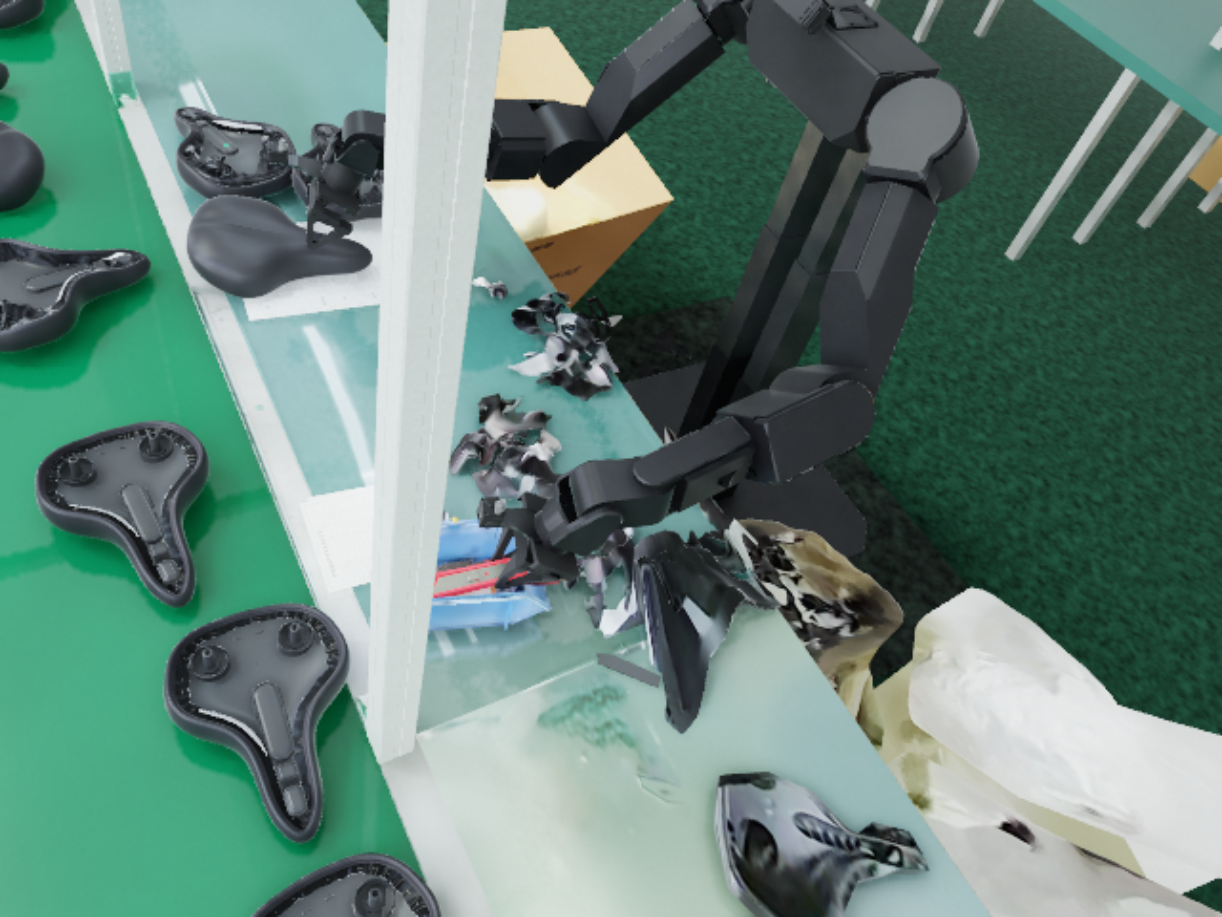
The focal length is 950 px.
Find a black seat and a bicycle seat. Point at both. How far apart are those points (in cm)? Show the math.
Black seat: at (268, 681), depth ≈ 103.3 cm
Bicycle seat: at (134, 484), depth ≈ 114.7 cm
Offset across the image ≈ 29.3 cm
Depth offset = 114.7 - 103.3 = 11.4 cm
Distance = sqrt(offset across the image^2 + depth offset^2) = sqrt(29.3^2 + 11.4^2) = 31.4 cm
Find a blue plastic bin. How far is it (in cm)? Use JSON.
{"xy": [529, 600], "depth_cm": 113.6}
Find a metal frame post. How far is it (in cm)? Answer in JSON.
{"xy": [440, 222], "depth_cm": 49.8}
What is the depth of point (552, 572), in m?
1.101
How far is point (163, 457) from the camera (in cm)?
117.6
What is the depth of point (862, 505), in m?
2.462
